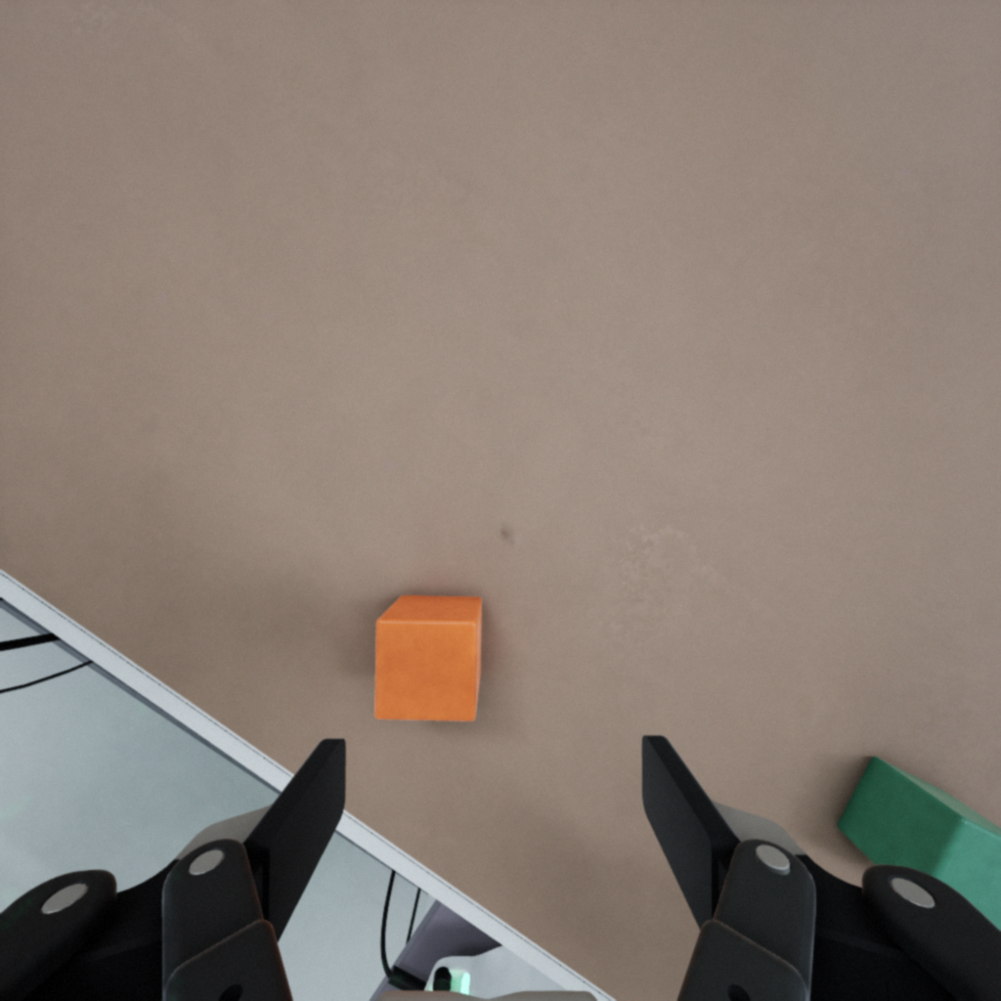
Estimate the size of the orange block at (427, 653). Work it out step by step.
Physical span ~ 6.3 cm
Edges: (426, 720), (429, 596)
Span in the image = sqrt((429 - 426)**2 + (720 - 596)**2) = 124 px
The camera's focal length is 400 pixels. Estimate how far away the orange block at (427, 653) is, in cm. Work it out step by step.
Distance from the camera = focal length * physical span / span in the image = 400 * 6.3 / 124 = 20.3 cm
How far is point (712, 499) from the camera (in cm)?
24.4
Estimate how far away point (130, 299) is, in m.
0.244
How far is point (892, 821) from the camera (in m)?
0.221
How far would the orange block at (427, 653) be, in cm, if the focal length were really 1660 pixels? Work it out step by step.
Distance from the camera = focal length * physical span / span in the image = 1660 * 6.3 / 124 = 84.3 cm
